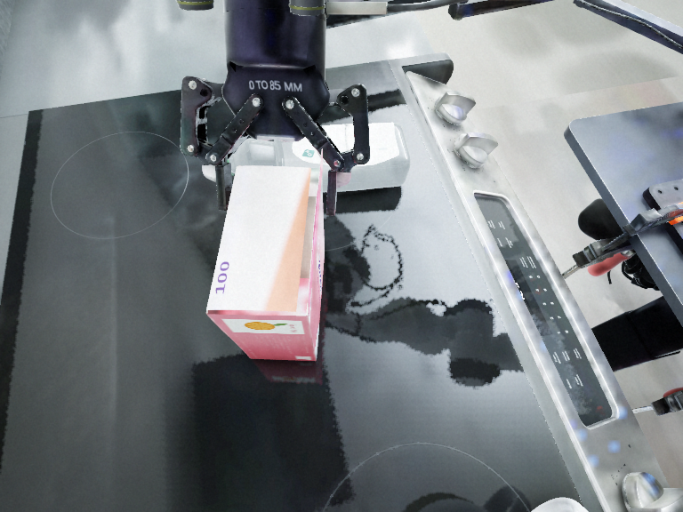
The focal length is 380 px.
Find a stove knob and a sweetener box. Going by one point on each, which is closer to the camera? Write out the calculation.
Stove knob: pixel (469, 152), depth ~ 50.7 cm
Sweetener box: pixel (285, 297), depth ~ 25.6 cm
Comparison: 25.6 < 50.7
Answer: sweetener box
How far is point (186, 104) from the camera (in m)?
0.298
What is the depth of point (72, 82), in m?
0.559
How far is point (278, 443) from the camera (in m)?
0.353
